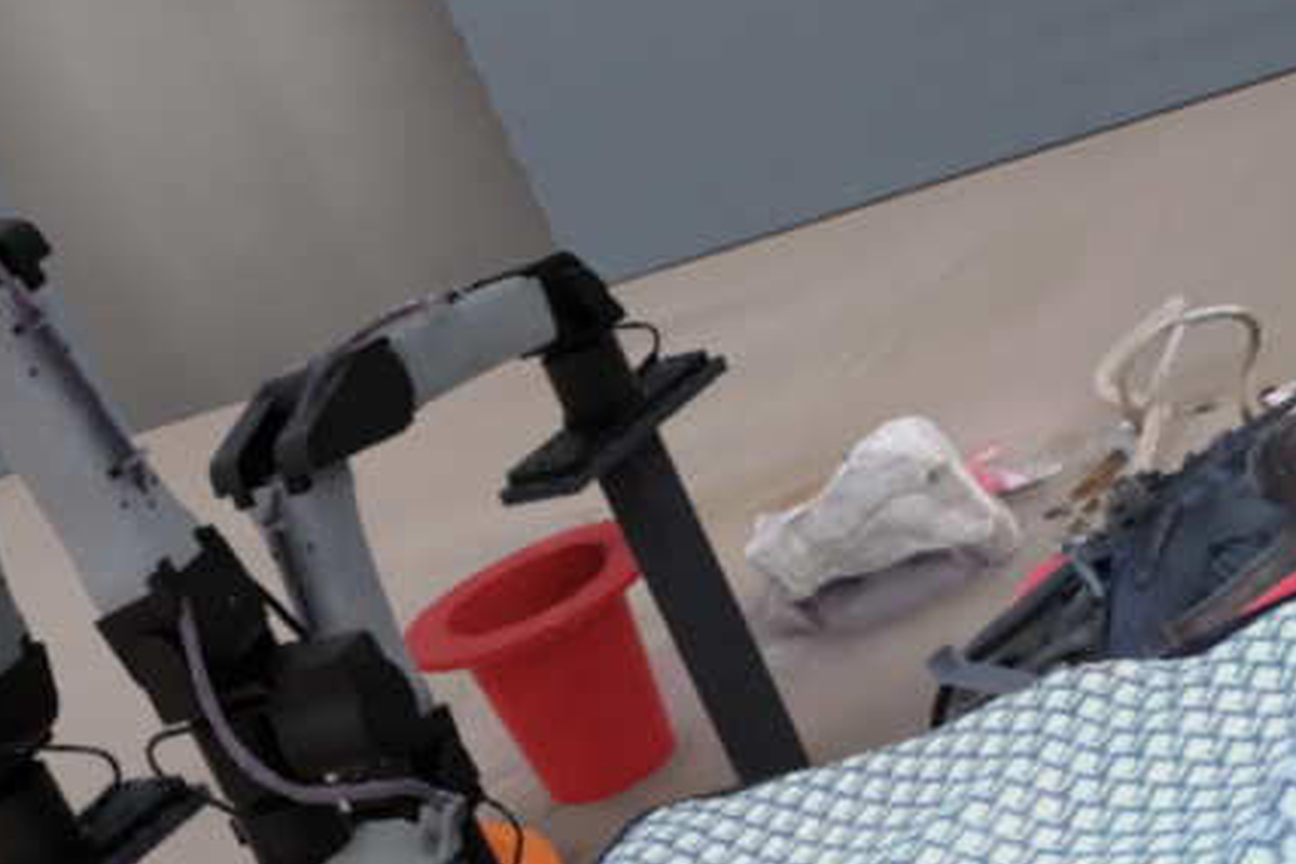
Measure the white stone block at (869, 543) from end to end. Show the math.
Real span: about 20.9 cm
Endpoints: (785, 607), (968, 471)
Apparent span = sqrt((968 - 785)^2 + (607 - 471)^2) = 228 px
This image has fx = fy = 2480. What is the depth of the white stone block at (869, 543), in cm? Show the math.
Distance from the camera = focal length * real span / apparent span = 2480 * 20.9 / 228 = 227.3 cm
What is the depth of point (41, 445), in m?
1.333
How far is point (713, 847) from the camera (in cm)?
119.9
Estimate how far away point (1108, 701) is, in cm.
110.5
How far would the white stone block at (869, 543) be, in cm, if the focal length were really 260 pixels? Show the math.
Distance from the camera = focal length * real span / apparent span = 260 * 20.9 / 228 = 23.8 cm
